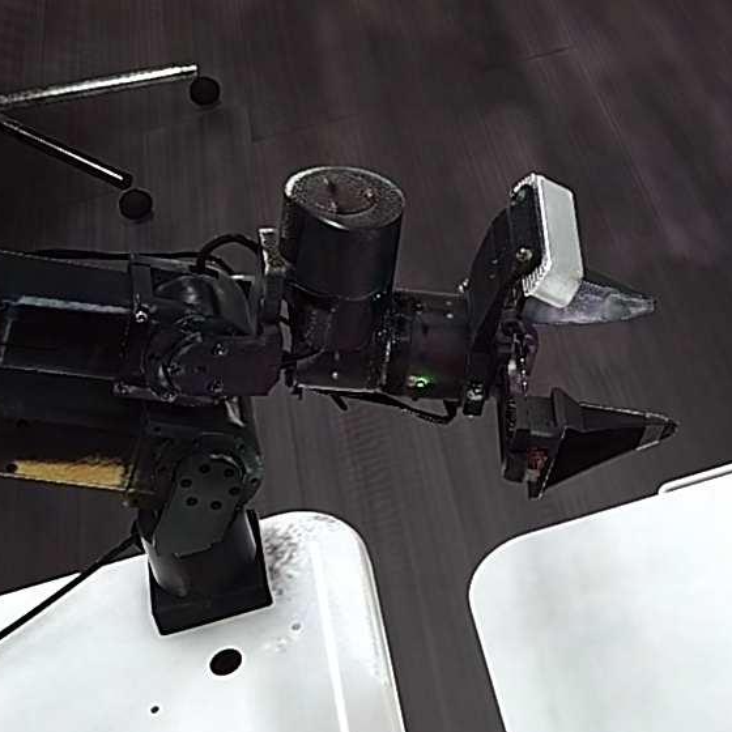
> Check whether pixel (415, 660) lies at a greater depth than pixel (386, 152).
No.
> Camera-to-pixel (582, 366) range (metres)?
2.20
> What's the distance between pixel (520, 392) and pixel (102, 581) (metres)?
0.30
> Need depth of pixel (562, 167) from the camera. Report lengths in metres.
2.56
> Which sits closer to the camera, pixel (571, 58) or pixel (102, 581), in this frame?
pixel (102, 581)
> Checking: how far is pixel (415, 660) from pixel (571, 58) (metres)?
1.29
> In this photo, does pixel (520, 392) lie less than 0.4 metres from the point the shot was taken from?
No.
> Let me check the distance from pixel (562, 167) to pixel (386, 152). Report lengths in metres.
0.31
